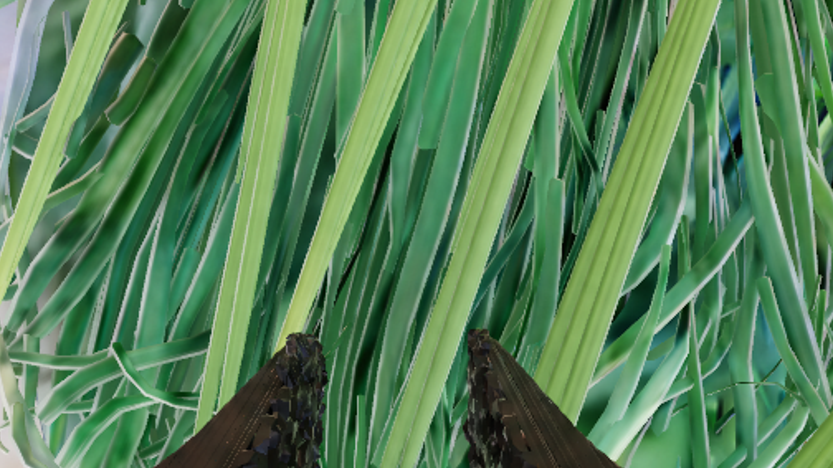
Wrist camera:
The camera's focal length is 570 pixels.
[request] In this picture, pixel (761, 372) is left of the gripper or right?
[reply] right
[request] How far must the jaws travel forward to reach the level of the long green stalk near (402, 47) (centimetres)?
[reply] 7.8 cm
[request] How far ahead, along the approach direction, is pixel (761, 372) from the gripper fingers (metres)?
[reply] 0.058 m
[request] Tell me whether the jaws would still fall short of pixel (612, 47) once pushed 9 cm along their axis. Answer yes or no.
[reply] yes
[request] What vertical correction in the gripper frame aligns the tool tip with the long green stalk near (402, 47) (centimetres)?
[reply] 3.5 cm up
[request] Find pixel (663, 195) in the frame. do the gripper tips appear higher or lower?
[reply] lower
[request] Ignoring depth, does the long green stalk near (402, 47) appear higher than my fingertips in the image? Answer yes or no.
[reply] yes
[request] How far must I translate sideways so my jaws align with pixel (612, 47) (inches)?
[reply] 2.8 in right
